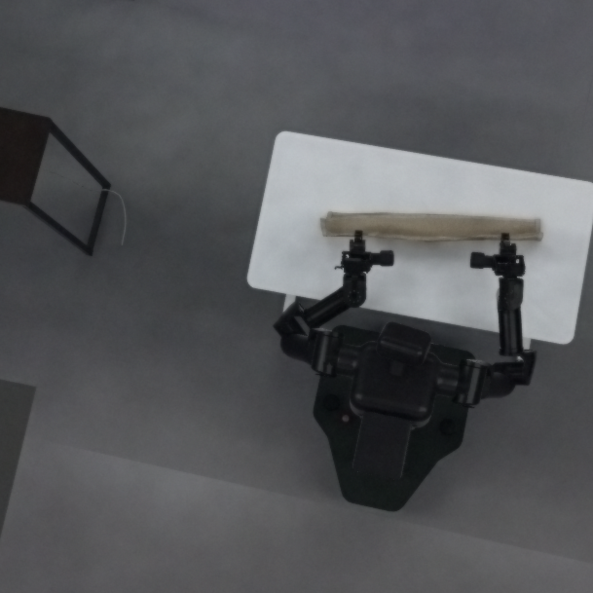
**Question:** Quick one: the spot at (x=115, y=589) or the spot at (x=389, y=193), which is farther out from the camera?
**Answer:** Between the spot at (x=389, y=193) and the spot at (x=115, y=589), the more distant from the lens is the spot at (x=115, y=589).

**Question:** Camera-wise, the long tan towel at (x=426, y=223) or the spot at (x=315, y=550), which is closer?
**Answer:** Looking at the long tan towel at (x=426, y=223) and the spot at (x=315, y=550), what sits nearer the lens is the long tan towel at (x=426, y=223).

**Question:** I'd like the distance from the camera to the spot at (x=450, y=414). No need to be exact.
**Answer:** The z-distance from the camera to the spot at (x=450, y=414) is 4.3 m.

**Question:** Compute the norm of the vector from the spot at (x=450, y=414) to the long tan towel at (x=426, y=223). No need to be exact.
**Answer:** The distance from the spot at (x=450, y=414) to the long tan towel at (x=426, y=223) is 0.8 m.

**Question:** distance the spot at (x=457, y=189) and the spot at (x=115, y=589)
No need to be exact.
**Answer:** Straight-line distance, the spot at (x=457, y=189) to the spot at (x=115, y=589): 2.2 m.

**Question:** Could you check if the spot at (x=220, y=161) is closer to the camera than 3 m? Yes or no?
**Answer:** no

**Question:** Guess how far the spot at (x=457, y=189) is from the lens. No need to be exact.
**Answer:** The spot at (x=457, y=189) is at a depth of 4.0 m.

